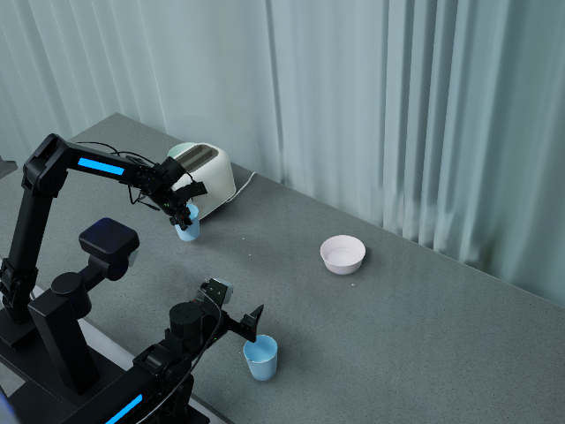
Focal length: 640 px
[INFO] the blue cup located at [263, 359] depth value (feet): 5
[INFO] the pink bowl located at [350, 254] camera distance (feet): 6
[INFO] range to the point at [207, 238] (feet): 6
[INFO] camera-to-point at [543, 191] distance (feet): 5
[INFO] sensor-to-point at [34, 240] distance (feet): 5
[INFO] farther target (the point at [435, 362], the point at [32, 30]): point at [32, 30]
